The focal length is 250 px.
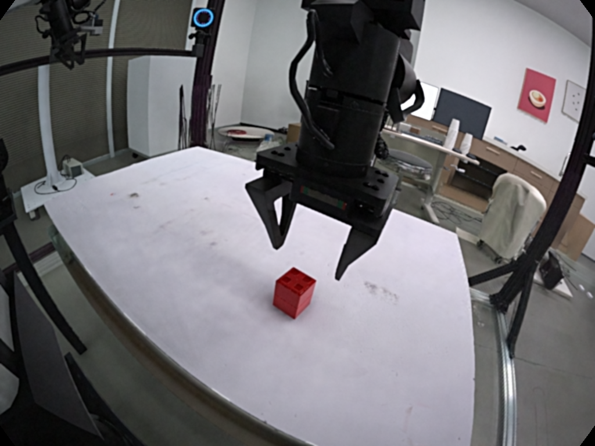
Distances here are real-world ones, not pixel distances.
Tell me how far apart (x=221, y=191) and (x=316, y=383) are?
0.397 meters

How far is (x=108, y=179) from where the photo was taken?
0.461m

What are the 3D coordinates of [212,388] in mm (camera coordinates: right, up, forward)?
(-72, -141, 170)

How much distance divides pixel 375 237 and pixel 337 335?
138mm

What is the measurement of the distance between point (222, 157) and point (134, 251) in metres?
0.440

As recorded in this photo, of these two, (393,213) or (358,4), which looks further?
(393,213)

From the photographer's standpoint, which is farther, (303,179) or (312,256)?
(312,256)

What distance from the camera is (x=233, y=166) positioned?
61.9 centimetres

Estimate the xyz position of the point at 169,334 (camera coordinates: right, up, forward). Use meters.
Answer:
(-0.127, -0.110, 0.206)

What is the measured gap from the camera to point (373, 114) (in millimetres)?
143

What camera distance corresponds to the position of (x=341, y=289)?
0.993ft

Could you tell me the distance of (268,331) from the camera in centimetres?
23.4

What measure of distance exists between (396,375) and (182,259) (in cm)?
28.8

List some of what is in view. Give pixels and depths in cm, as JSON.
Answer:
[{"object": "red toy building brick", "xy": [297, 292], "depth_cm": 23.4}, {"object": "chair", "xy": [504, 227], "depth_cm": 144.0}]

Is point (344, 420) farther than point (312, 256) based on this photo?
No

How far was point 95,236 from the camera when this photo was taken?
0.297 m

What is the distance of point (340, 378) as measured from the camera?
0.198 metres

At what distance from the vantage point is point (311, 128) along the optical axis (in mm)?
141
